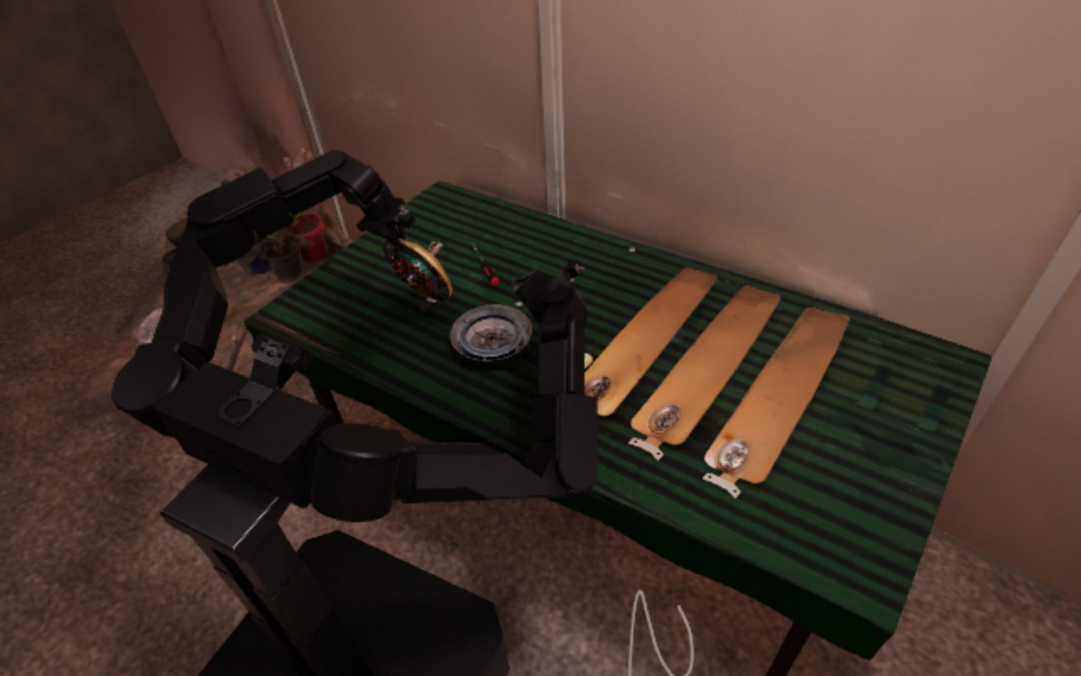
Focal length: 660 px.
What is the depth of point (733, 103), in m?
1.547
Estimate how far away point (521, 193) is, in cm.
217.9
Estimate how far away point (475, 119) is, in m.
2.106
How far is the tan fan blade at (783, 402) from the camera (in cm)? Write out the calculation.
Real span ≈ 13.0 cm
Edge pixels: (753, 383), (802, 415)
Span in the image = √((802 - 753)² + (415 - 383)²) = 59 px
Distance = focal length × real span / span in the image = 660 × 13.0 / 59 = 145.4 cm
